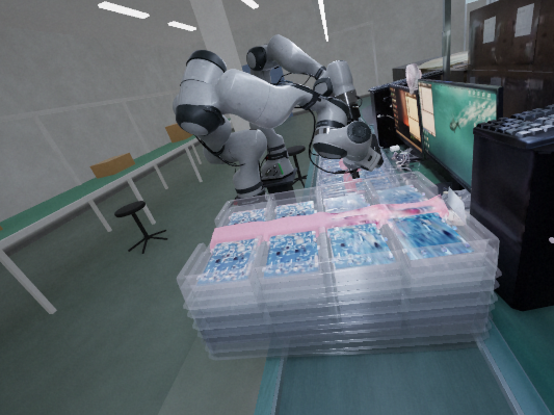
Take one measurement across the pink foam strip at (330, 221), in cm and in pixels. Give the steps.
Actual size: about 55.2 cm
Edges: (212, 237), (446, 207)
Apparent size = sqrt((446 - 212)^2 + (237 - 207)^2) = 236 px
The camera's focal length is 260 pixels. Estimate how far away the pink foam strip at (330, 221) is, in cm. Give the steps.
Depth = focal length * actual size / apparent size = 260 * 55.2 / 236 = 60.8 cm
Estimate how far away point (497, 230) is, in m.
0.541
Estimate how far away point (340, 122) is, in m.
0.802
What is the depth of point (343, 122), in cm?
80.9
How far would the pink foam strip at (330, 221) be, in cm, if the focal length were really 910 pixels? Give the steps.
Depth = focal length * actual size / apparent size = 910 * 55.2 / 236 = 212.8 cm
